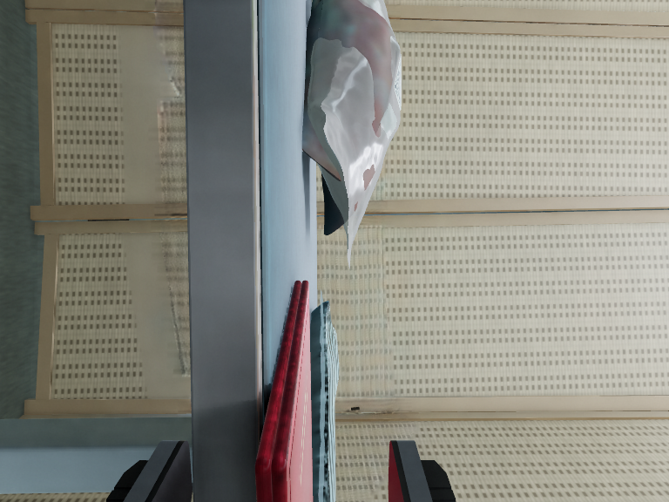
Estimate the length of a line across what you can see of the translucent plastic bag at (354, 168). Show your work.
True size ≈ 18.4 cm
Edge pixels: (354, 47), (354, 239)
Apparent size = 239 − 47 = 192 px
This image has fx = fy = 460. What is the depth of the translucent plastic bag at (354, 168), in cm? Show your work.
Depth = focal length × true size / apparent size = 460 × 18.4 / 192 = 44.1 cm
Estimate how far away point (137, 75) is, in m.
1.157
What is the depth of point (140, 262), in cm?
117.1
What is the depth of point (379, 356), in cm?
116.2
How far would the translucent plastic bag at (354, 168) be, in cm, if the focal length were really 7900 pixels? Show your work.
Depth = focal length × true size / apparent size = 7900 × 18.4 / 192 = 757.1 cm
